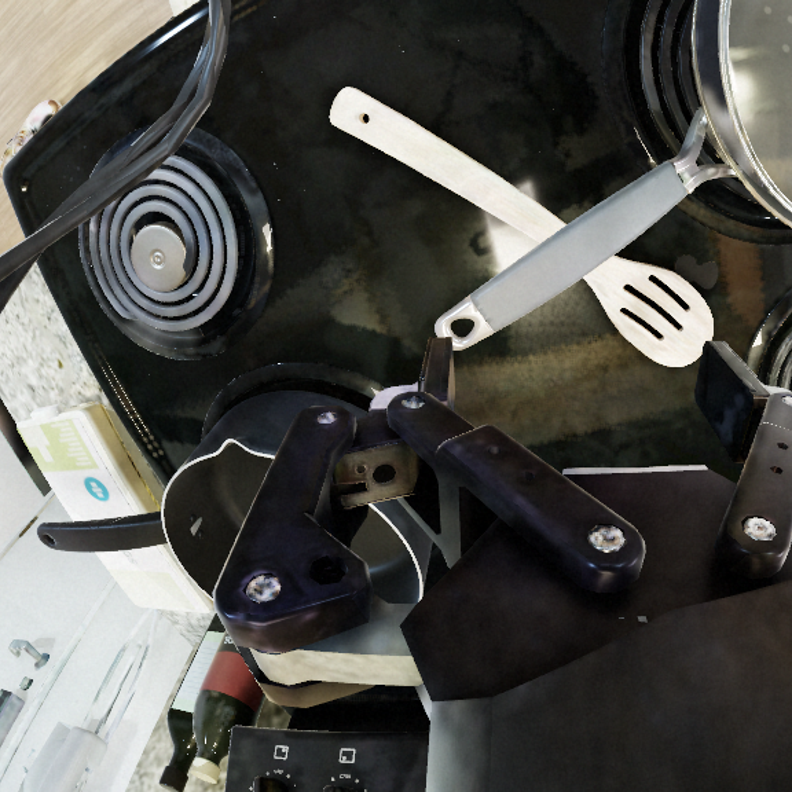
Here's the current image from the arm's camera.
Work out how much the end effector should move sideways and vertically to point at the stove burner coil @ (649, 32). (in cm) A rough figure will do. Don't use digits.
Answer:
right: seven centimetres, then up: thirteen centimetres
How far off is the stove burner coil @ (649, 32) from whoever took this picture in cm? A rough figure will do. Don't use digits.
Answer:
twenty-five centimetres
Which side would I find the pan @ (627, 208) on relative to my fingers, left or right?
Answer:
right
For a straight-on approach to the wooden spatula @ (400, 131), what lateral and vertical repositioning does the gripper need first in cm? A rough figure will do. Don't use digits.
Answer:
left: eight centimetres, then up: seven centimetres
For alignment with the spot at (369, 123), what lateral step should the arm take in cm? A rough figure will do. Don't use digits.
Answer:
left: ten centimetres
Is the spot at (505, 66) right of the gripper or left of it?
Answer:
left
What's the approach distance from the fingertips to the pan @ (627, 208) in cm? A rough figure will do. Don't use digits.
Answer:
nine centimetres
